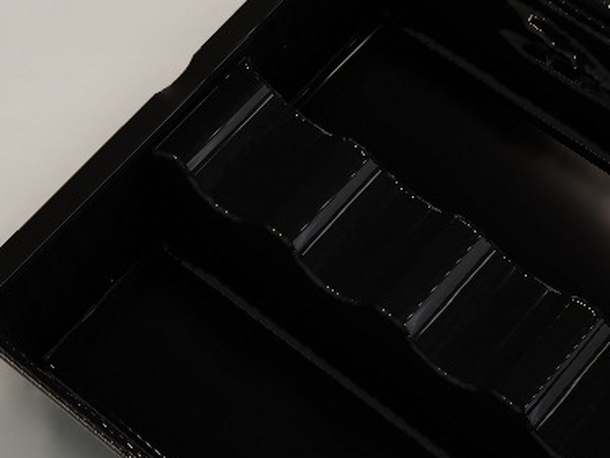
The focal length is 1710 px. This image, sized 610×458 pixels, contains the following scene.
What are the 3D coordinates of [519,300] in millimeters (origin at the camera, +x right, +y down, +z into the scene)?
(46, 16, 380)

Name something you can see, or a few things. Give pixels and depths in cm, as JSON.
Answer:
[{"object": "black plastic container", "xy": [337, 329], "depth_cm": 38.8}]

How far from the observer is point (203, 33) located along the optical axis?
0.441 metres

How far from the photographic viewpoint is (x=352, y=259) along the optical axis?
1.259 feet

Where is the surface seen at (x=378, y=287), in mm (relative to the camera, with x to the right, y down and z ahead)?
(16, 13, 377)

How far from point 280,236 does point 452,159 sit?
0.064 m

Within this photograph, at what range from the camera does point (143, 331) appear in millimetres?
401

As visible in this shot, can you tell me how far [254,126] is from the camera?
1.301 ft

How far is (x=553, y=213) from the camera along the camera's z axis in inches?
16.46

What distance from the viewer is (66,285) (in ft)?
1.275

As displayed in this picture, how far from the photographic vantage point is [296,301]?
0.392 metres

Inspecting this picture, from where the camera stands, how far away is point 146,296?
40.6 cm
